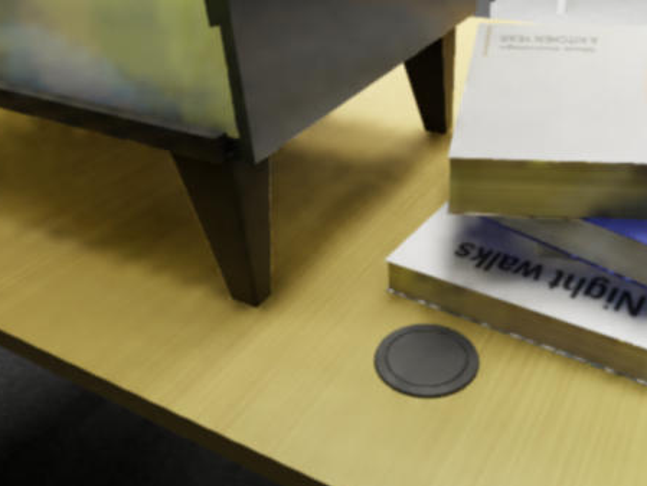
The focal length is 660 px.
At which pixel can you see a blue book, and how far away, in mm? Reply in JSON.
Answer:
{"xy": [628, 258], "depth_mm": 302}

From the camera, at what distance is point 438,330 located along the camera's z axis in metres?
0.348

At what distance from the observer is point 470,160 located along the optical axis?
1.018 feet

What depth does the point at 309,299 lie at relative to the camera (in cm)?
38.4

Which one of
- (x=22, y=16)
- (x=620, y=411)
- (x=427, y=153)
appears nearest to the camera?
(x=620, y=411)

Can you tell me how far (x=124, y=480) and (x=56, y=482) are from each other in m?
0.121

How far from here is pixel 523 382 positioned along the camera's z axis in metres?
0.314

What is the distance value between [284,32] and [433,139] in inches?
10.25

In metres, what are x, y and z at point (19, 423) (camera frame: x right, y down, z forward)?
(-0.588, 0.350, 1.325)

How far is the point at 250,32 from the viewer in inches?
11.74

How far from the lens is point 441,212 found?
16.17 inches

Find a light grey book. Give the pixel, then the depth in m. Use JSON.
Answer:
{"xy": [610, 101], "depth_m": 0.352}

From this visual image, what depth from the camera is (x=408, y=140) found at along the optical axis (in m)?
0.555

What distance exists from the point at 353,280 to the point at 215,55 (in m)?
0.158

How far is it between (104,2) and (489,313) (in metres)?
0.248

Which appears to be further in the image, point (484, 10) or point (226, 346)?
point (484, 10)

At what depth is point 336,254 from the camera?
42.1 cm

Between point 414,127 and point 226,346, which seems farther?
point 414,127

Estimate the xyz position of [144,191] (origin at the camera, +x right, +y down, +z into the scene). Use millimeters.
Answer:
(-136, -40, 514)
